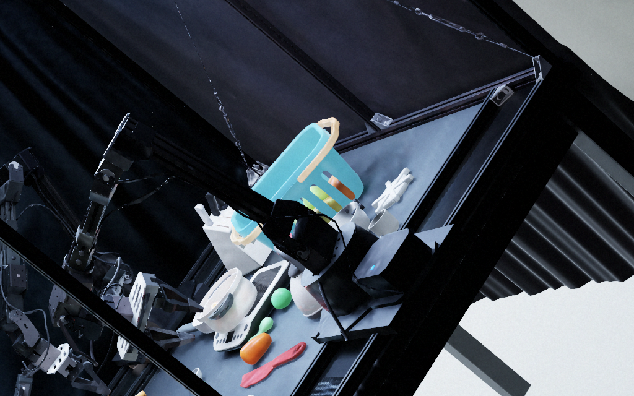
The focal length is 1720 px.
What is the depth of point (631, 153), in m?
2.710
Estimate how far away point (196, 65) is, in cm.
349.4
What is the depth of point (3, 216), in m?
3.346
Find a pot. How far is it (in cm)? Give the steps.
Location: (231, 299)
Opposite edges: (208, 325), (247, 279)
Size in pixels = √((247 - 208)² + (325 - 279)²) = 60 px
Real size ≈ 10.6 cm
Distance from the camera = focal length · real size / size in pixels = 1720 · 10.6 / 60 = 303.9 cm
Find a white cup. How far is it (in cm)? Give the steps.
Location: (382, 226)
Opposite edges: (376, 234), (393, 215)
Size in pixels = √((393 - 376)² + (234 - 215)²) = 25 px
Real size ≈ 4.1 cm
Distance from the camera = focal length · real size / size in pixels = 1720 · 4.1 / 25 = 282.1 cm
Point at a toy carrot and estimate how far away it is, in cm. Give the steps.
Location: (250, 351)
Opposite edges: (243, 360), (269, 335)
Size in pixels = √((269 - 243)² + (360 - 335)²) = 36 px
Real size ≈ 6.1 cm
Distance from the camera = focal length · real size / size in pixels = 1720 · 6.1 / 36 = 291.4 cm
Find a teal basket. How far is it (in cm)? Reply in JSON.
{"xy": [304, 151], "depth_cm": 316.7}
